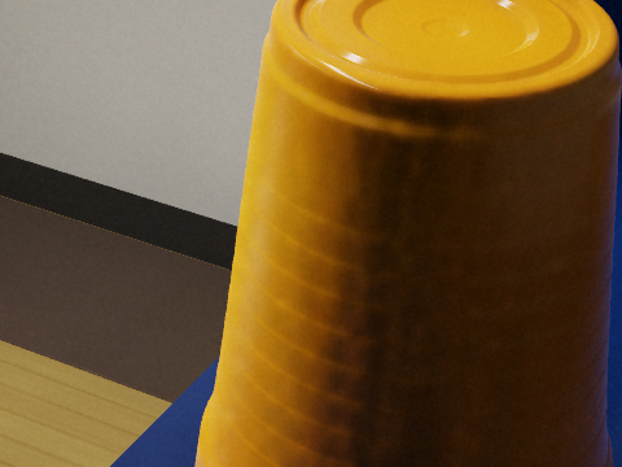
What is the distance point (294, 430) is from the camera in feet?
0.863

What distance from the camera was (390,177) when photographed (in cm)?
23.6

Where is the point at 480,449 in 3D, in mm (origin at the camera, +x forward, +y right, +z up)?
(257, 28, -36)

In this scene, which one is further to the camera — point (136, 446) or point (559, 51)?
point (136, 446)

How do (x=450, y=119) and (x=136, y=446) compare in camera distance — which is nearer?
(x=450, y=119)

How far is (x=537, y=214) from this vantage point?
241mm

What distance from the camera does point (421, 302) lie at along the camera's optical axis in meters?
0.244

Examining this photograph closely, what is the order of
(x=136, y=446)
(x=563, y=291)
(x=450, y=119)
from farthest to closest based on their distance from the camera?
(x=136, y=446) → (x=563, y=291) → (x=450, y=119)

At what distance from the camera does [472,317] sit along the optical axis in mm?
245

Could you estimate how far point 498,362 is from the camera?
25.1 centimetres

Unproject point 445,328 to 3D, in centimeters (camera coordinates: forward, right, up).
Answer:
(24.6, 2.1, -1.5)

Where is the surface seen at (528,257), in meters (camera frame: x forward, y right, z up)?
(0.244, 0.034, -0.004)

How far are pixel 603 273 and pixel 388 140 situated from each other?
0.169 ft

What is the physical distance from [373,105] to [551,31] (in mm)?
38

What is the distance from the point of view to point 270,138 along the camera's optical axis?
0.250 metres

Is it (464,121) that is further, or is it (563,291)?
(563,291)

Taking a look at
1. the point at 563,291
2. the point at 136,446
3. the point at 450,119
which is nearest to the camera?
the point at 450,119

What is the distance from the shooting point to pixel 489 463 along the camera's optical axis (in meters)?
0.259

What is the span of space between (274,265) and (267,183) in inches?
0.54

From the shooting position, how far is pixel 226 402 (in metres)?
0.280

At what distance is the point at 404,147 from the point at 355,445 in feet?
0.180
